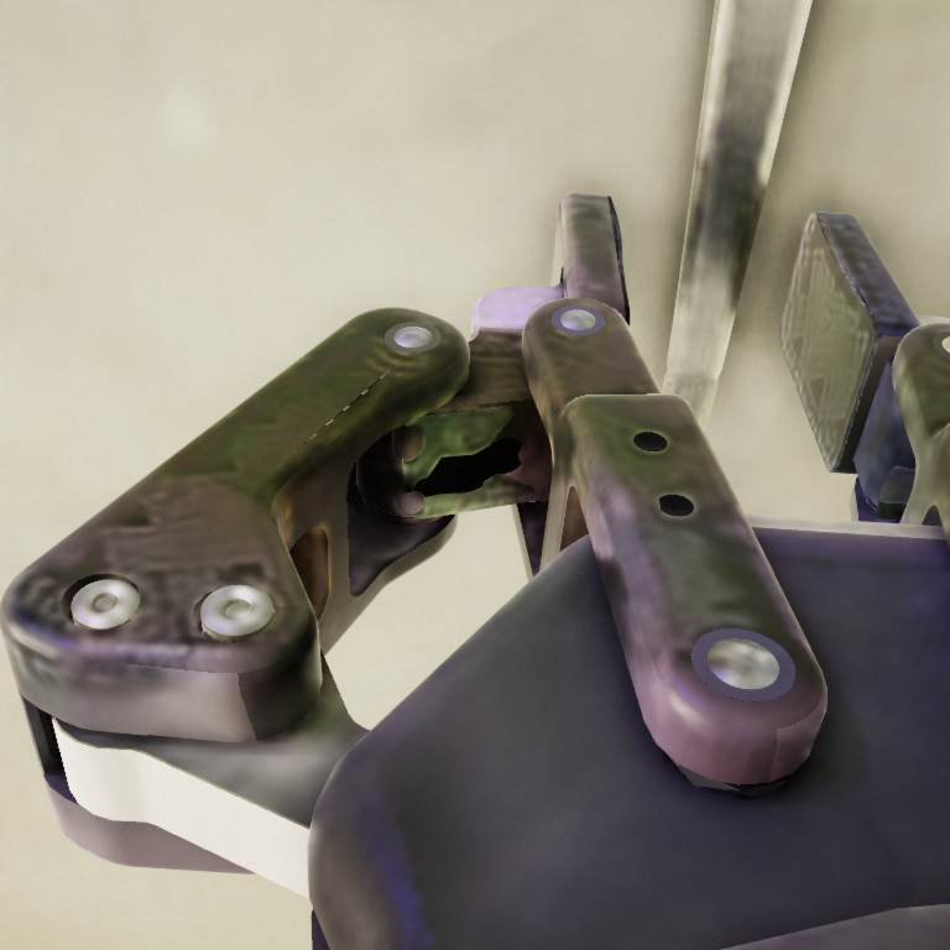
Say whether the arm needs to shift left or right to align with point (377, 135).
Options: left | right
left
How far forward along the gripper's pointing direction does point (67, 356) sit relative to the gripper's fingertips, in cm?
0.6 cm
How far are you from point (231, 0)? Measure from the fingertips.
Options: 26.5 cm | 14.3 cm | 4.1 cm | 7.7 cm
7.7 cm
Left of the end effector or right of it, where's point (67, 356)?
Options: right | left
left
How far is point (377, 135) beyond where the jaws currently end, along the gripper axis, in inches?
0.3 in
